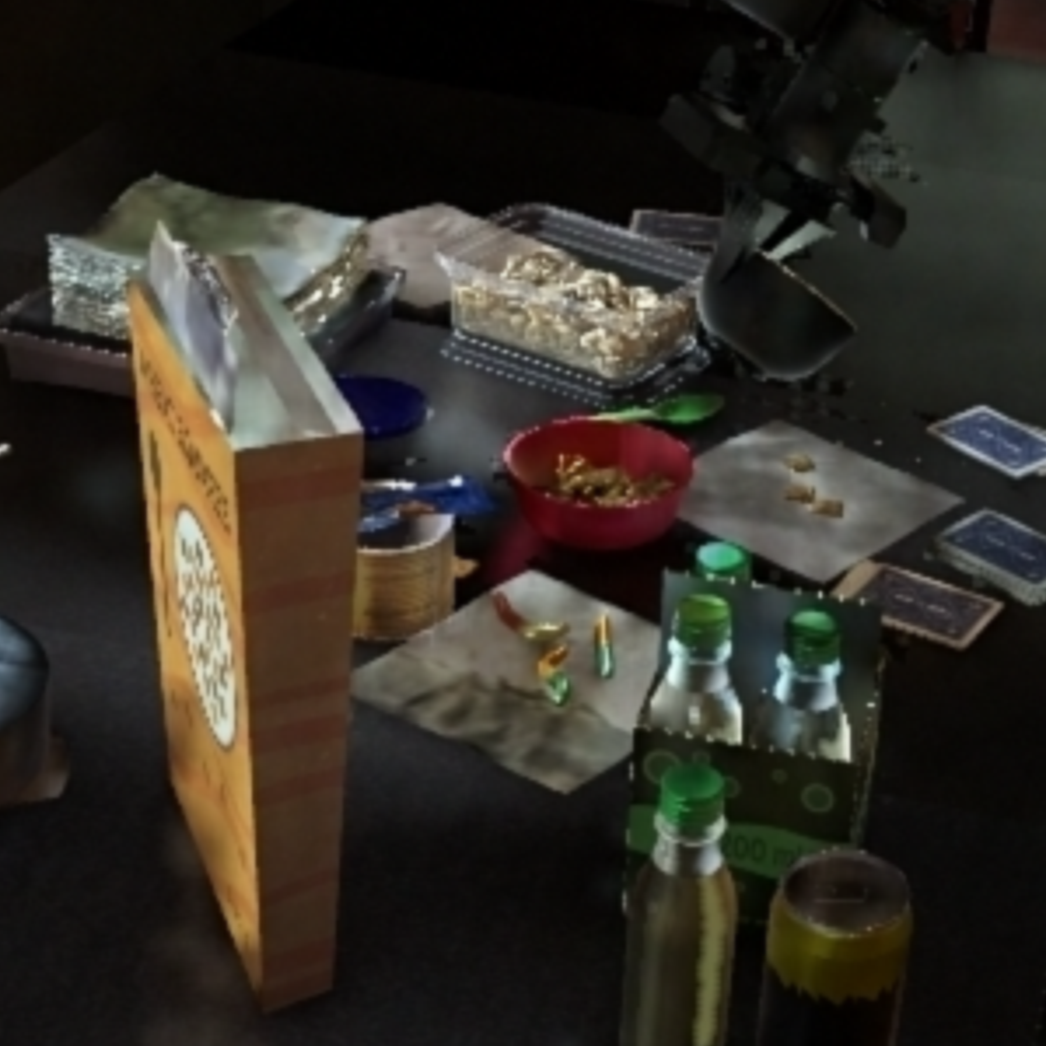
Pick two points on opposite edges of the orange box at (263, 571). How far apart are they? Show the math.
Real size ≈ 34.5 cm
Edge pixels: (235, 255), (301, 999)
Apparent size = √((301 - 235)² + (999 - 255)²) = 747 px
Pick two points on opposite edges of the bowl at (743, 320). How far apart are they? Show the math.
Real size ≈ 10.0 cm
Edge pixels: (703, 272), (824, 363)
Apparent size = √((824 - 703)² + (363 - 272)²) = 151 px
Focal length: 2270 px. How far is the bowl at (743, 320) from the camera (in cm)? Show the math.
Depth = focal length · real size / apparent size = 2270 · 10.0 / 151 = 150.3 cm
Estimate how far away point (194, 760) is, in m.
1.116
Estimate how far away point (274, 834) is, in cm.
100.6
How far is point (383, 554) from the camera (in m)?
1.298
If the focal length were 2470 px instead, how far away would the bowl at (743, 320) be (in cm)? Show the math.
Depth = focal length · real size / apparent size = 2470 · 10.0 / 151 = 163.6 cm
